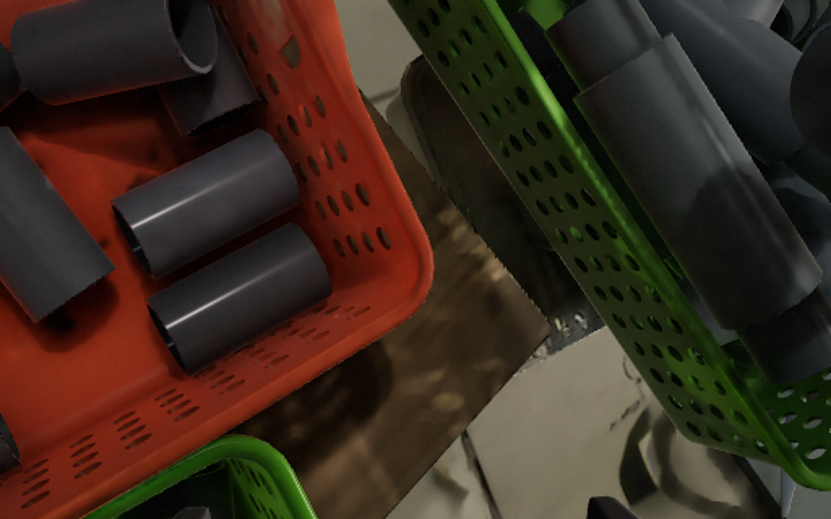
grip width for the grey short pipe seen at (237, 171):
0.030 metres
the grey short pipe seen at (237, 171) len:
0.064 metres
